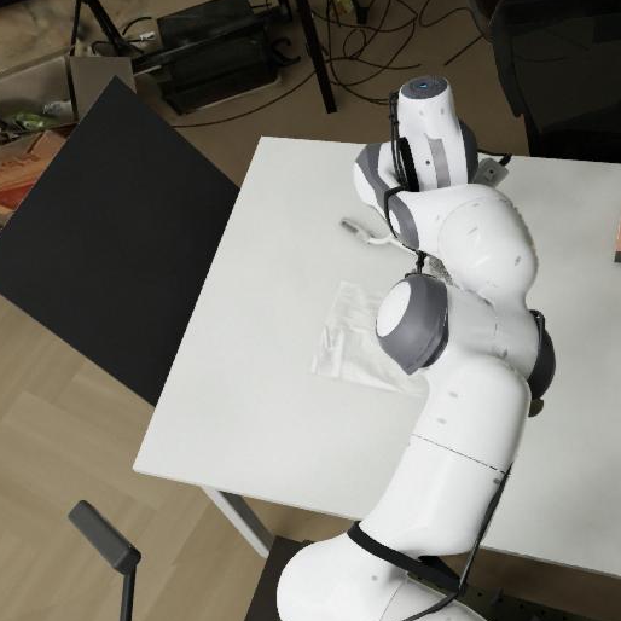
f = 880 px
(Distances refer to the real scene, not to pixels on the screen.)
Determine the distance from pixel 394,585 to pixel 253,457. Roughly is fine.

0.7 metres.

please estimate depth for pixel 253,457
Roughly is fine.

1.6 metres.

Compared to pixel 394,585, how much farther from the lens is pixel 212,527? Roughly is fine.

1.4 metres.

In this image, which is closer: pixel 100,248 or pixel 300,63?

Pixel 100,248.

